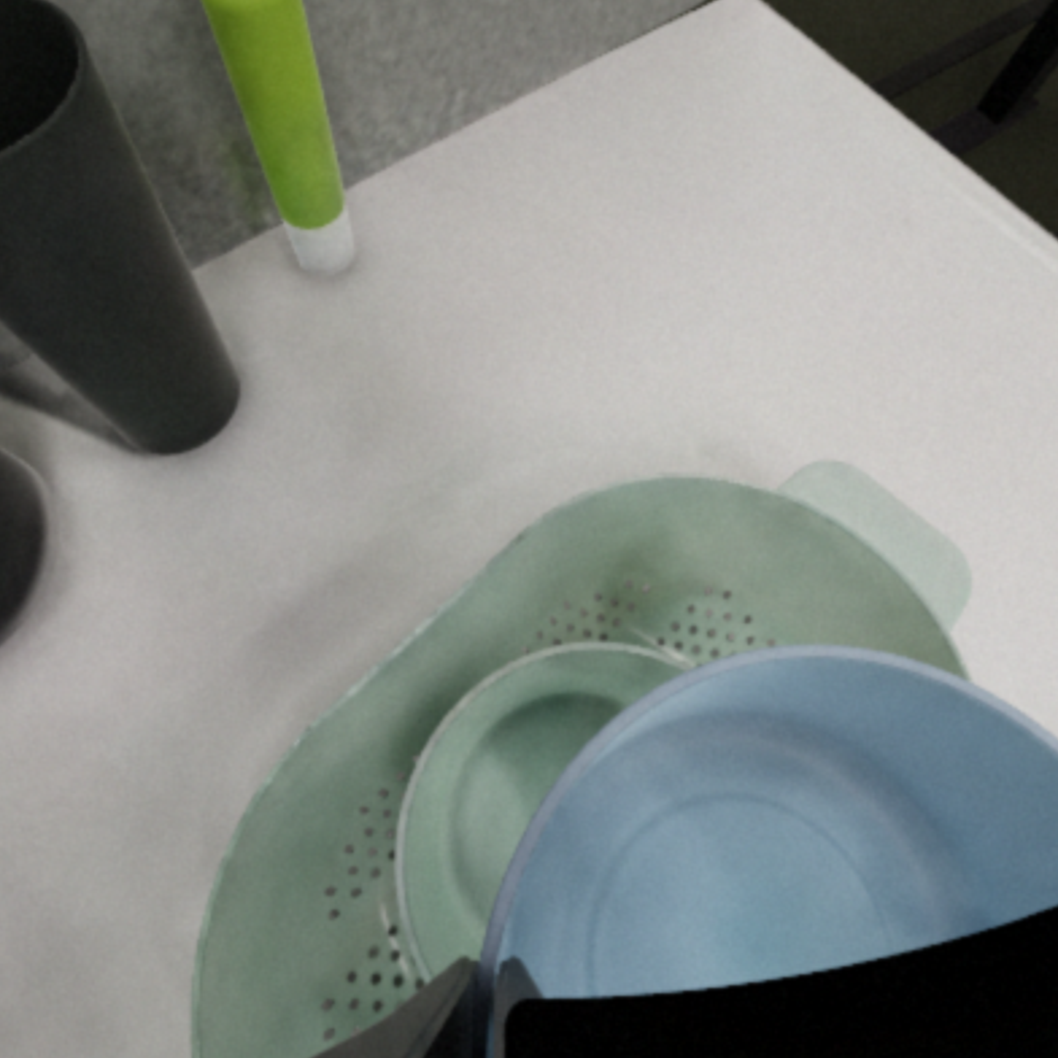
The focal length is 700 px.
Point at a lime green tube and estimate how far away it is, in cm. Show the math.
Pixel: (284, 122)
Opposite edges: (246, 120), (323, 95)
Span in the image = √((323 − 246)² + (120 − 95)²) = 81 px
Real span ≈ 3.5 cm
Distance = focal length × real span ÷ span in the image = 700 × 3.5 ÷ 81 = 30.2 cm
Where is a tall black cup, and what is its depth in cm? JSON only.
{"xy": [39, 211], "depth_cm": 20.7}
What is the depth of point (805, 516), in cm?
25.9
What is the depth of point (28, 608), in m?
0.307
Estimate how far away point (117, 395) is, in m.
0.291
